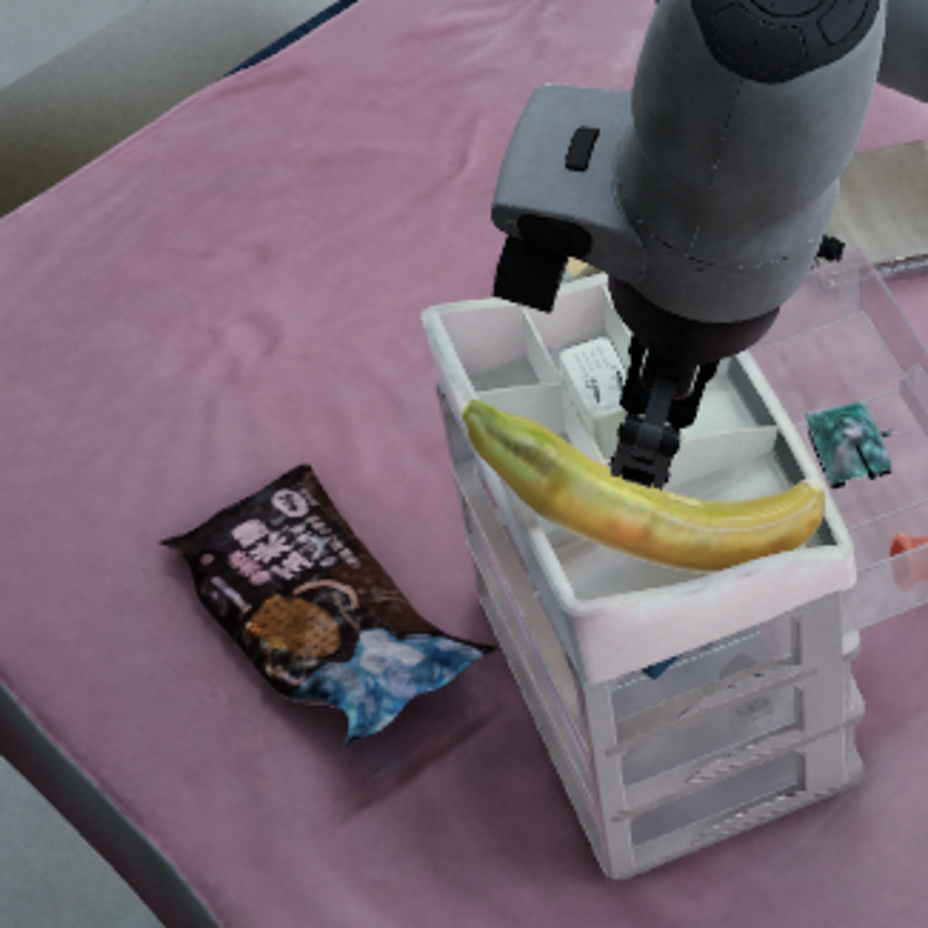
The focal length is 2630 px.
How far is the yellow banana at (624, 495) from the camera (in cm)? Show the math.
Physical span ≈ 16.0 cm
Edge pixels: (488, 463), (807, 540)
Apparent span = sqrt((807 - 488)^2 + (540 - 463)^2) = 328 px
Distance from the camera = focal length * physical span / apparent span = 2630 * 16.0 / 328 = 128.3 cm
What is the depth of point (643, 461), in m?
1.120
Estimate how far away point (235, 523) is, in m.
1.540
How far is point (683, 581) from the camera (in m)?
1.289
